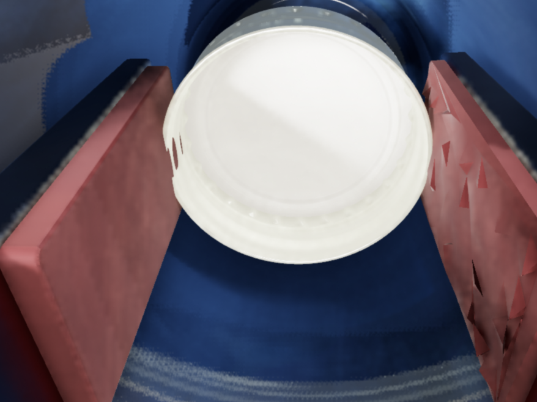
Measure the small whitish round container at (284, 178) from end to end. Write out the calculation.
Physical size ~ 3.9 cm
Endpoints: (193, 65), (407, 214)
Size in pixels = sqrt((407 - 193)**2 + (214 - 65)**2) = 261 px
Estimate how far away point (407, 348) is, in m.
0.084
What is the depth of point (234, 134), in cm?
8.2
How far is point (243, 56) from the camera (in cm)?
7.5
